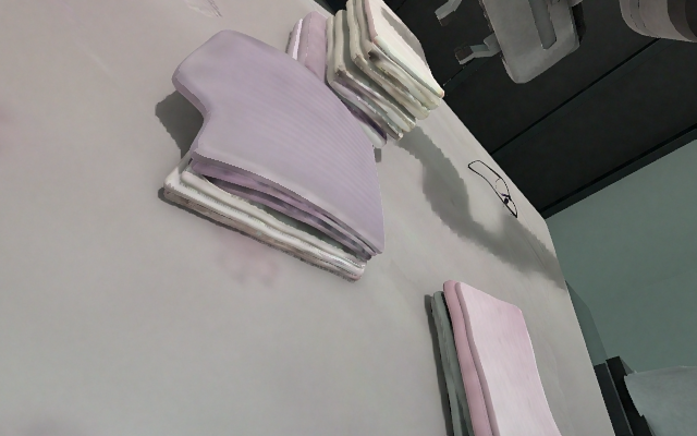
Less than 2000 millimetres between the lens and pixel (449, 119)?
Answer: Yes.
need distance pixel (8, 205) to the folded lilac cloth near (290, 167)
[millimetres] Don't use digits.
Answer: One hundred thirty-five millimetres.
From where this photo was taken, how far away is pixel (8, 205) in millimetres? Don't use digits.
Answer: One hundred fifty-nine millimetres.
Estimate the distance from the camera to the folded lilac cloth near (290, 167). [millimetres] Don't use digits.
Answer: Two hundred twenty-six millimetres.
